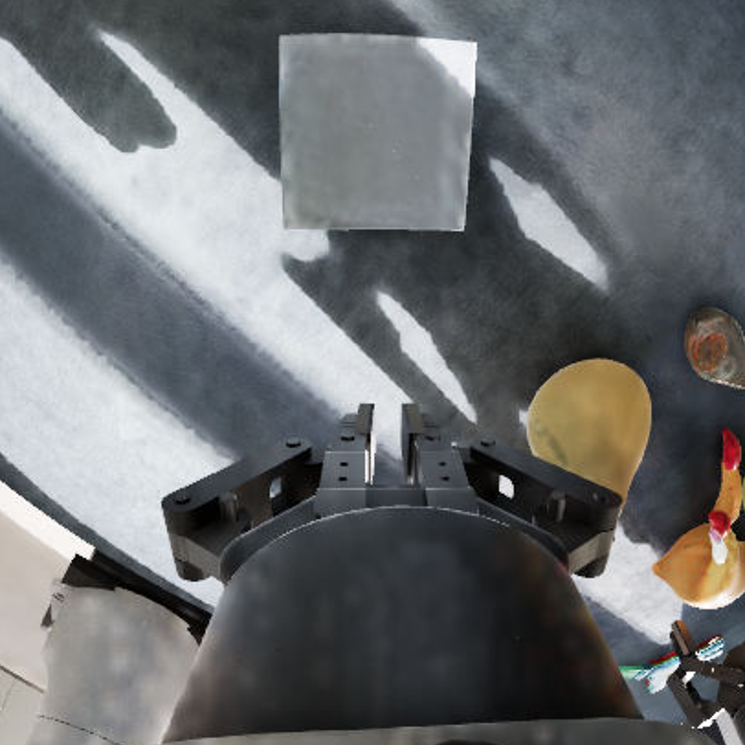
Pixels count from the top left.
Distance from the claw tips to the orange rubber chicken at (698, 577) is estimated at 0.305 m.
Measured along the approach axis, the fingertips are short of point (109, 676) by 0.033 m.
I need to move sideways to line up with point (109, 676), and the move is 0.225 m left.
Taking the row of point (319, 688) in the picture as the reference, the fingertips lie above it.
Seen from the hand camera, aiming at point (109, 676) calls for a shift down.
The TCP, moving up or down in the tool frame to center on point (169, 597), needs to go 0.232 m down.
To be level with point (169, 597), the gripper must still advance 0.129 m.
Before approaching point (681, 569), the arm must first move 0.243 m right and 0.166 m down.
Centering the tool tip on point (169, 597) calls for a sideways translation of 0.198 m left.
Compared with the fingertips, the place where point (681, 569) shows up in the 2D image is lower.
